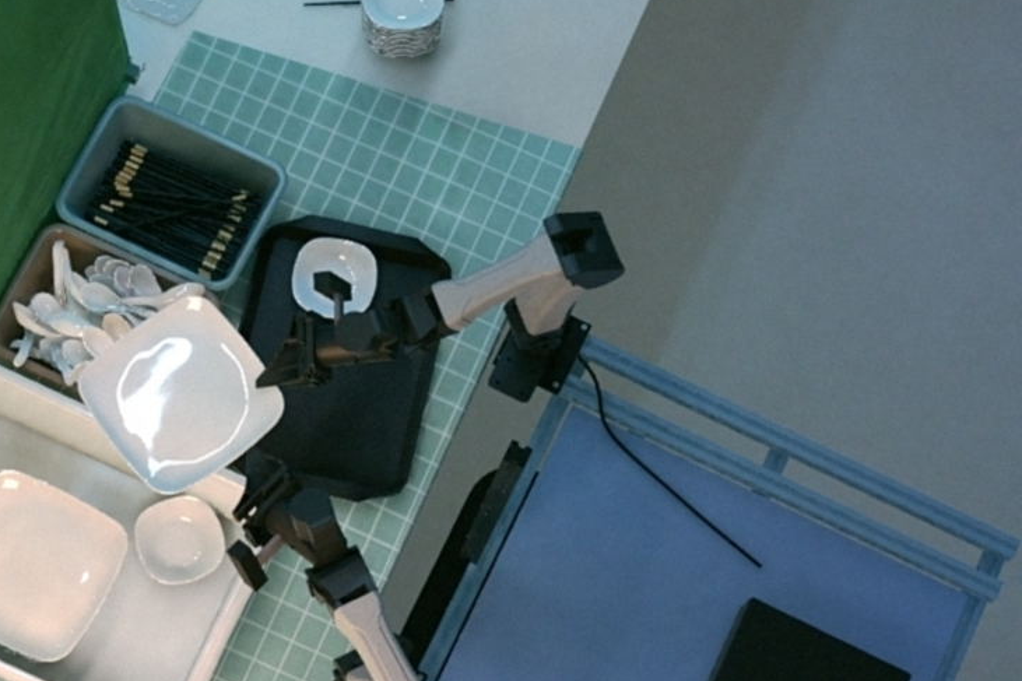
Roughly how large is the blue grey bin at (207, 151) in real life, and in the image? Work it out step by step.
Actual size ≈ 30.3 cm
Edges: (82, 149), (261, 234)
Size in the image = √((261 − 82)² + (234 − 149)²) = 198 px
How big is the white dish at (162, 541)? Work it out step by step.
Actual size ≈ 12.8 cm
Edges: (138, 553), (220, 526)
Size in the image = √((220 − 138)² + (553 − 526)²) = 86 px
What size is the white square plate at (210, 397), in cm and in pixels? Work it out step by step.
Actual size ≈ 24.2 cm
Edges: (113, 446), (248, 345)
Size in the image = √((248 − 113)² + (446 − 345)²) = 169 px
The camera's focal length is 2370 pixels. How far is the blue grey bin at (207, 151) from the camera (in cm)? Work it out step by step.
Depth = focal length × actual size / size in the image = 2370 × 30.3 / 198 = 362.7 cm
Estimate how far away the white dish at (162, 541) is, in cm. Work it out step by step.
Depth = focal length × actual size / size in the image = 2370 × 12.8 / 86 = 352.7 cm
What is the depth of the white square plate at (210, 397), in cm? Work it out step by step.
Depth = focal length × actual size / size in the image = 2370 × 24.2 / 169 = 339.4 cm
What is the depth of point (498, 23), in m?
3.788
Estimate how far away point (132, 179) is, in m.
3.675
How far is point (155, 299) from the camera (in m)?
3.526
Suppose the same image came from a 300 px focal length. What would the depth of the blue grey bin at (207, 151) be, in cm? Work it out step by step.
Depth = focal length × actual size / size in the image = 300 × 30.3 / 198 = 45.9 cm
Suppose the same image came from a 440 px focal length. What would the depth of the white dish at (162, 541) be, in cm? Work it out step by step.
Depth = focal length × actual size / size in the image = 440 × 12.8 / 86 = 65.5 cm
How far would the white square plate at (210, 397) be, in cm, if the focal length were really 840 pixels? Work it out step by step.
Depth = focal length × actual size / size in the image = 840 × 24.2 / 169 = 120.3 cm
